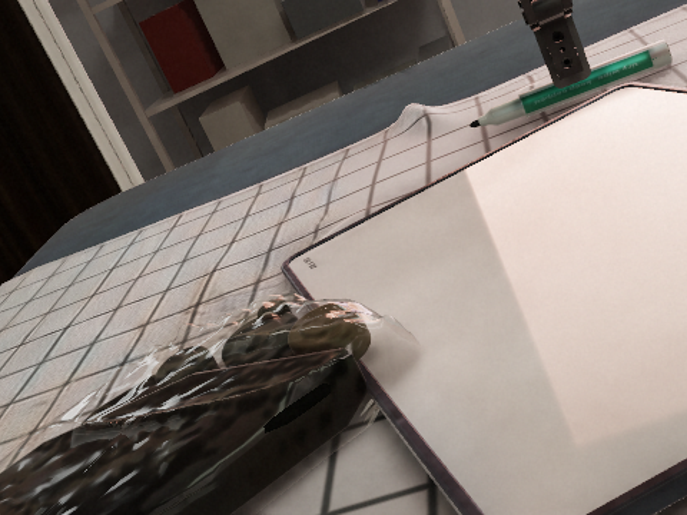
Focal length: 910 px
Is the spot at pixel x=583, y=332 in front of the spot at pixel x=566, y=459, as seen from the camera? Return JSON.
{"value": false}

The marker at pixel x=629, y=62 is less than 40 centimeters from camera, true? Return JSON.
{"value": false}

Is distance camera to the spot at pixel x=36, y=238 smaller than 290 centimeters? Return JSON.
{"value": true}

How far is the spot at pixel x=629, y=103 from me, looking through this camera in cm? Return JSON.
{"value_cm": 49.5}

How far off is the spot at pixel x=5, y=143 from whoever took this picture in cm? Return JSON.
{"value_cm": 129.8}

closer one? the spot at pixel x=551, y=192 / the spot at pixel x=420, y=455
Return JSON.
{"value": "spot at pixel x=420, y=455"}

Distance of the marker at pixel x=629, y=62 relative to the spot at pixel x=36, y=238 in cm? Return JSON.
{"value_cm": 99.6}

